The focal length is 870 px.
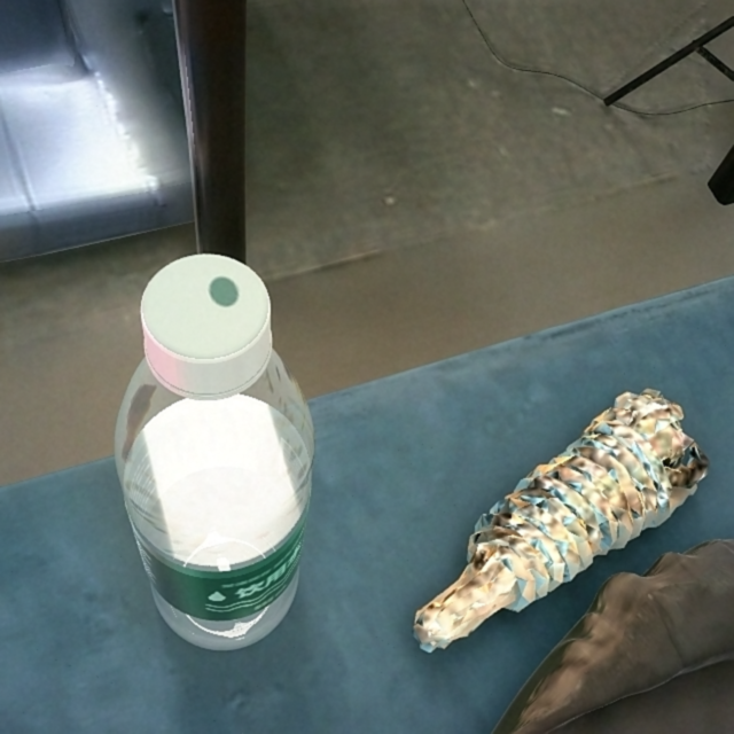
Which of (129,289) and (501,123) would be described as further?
(501,123)

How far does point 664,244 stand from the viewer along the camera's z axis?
1.502m

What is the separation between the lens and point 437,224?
1468 millimetres

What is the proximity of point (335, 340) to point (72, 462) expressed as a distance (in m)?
0.419

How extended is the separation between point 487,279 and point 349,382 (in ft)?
0.997

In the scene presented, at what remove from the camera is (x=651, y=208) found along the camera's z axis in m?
1.539

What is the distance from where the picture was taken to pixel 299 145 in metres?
1.517

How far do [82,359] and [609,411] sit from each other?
1.000m

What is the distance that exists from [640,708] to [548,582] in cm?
6.3

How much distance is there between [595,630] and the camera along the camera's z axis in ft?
1.200

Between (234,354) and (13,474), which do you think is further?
(13,474)

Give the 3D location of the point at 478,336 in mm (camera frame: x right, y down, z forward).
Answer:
(176, -48, 1370)

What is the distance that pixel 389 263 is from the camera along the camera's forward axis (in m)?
1.418

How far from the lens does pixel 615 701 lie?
0.367m

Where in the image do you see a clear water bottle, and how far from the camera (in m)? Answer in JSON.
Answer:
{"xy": [210, 587], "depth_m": 0.303}

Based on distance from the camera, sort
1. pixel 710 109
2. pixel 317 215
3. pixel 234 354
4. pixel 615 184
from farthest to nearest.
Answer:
pixel 710 109 > pixel 615 184 > pixel 317 215 > pixel 234 354

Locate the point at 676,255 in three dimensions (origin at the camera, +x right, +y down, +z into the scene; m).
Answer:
(0.529, -0.191, 1.494)

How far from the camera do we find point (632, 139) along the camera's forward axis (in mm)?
1615
